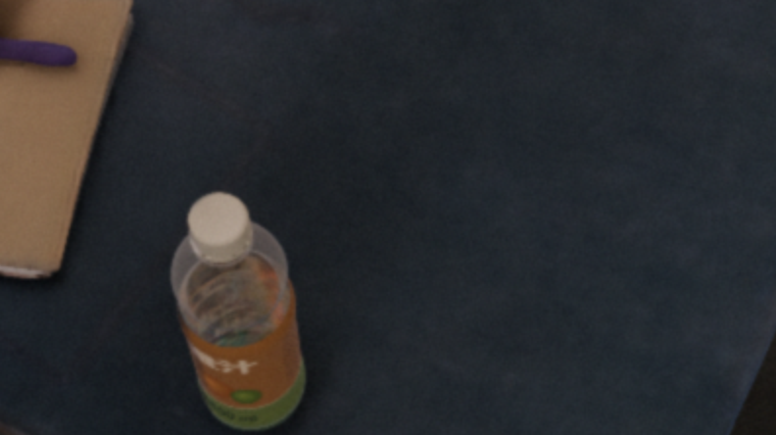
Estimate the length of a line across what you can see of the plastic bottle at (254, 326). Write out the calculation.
Physical span ≈ 5.8 cm
Edges: (187, 340), (295, 318)
Span in the image = sqrt((295 - 187)^2 + (340 - 318)^2) = 110 px
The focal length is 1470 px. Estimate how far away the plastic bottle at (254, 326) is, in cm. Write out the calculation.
Distance from the camera = focal length * physical span / span in the image = 1470 * 5.8 / 110 = 77.5 cm
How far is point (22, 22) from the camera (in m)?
1.00
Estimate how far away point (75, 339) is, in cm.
91.7
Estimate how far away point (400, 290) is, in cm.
92.2
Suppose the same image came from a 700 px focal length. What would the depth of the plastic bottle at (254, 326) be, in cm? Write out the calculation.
Distance from the camera = focal length * physical span / span in the image = 700 * 5.8 / 110 = 36.9 cm
